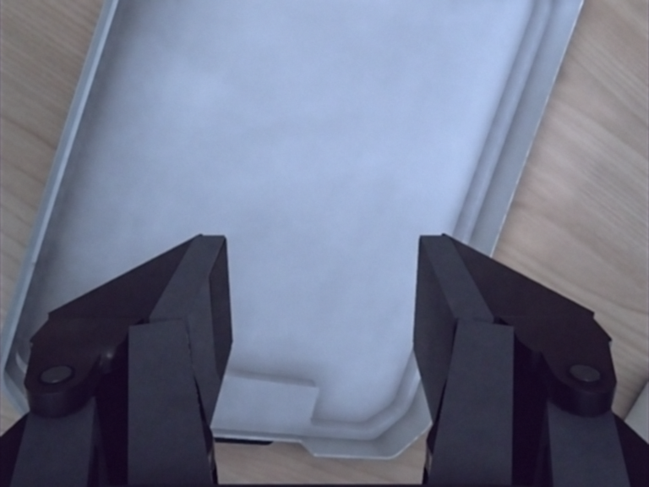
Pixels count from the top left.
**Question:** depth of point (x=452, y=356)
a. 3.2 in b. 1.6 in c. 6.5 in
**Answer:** a

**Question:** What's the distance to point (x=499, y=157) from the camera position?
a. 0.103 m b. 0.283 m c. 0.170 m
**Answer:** b

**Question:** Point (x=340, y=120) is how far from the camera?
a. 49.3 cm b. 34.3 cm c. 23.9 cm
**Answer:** c

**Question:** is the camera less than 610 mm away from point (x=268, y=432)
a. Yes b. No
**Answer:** a

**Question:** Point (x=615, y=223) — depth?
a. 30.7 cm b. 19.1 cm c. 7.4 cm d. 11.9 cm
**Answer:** a

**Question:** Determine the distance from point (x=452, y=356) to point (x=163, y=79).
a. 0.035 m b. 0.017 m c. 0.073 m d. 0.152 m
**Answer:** d

